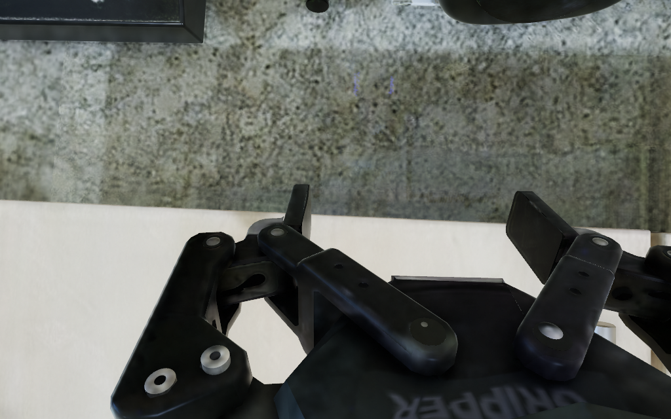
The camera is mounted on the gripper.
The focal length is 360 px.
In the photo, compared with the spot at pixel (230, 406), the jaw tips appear higher.
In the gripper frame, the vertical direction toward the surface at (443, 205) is down.
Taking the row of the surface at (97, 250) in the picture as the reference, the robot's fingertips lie above it.
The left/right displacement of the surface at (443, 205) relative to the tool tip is 11 centimetres right.
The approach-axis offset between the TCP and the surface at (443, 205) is 30 centimetres.
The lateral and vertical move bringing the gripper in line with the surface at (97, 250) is 18 centimetres left and 6 centimetres down.
